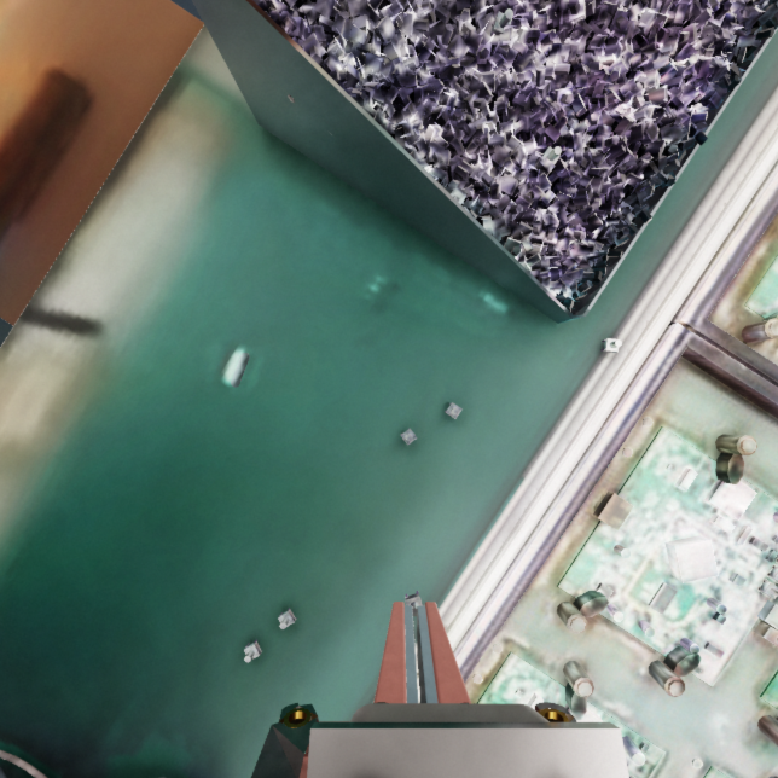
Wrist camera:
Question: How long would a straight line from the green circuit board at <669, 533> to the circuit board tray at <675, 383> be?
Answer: I get 7.8 cm.

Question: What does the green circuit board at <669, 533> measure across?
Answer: Close to 10.2 cm.

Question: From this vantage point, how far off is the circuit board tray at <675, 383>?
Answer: Maybe 21.4 cm.

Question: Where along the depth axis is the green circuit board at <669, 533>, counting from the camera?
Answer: I'd say 21.4 cm.

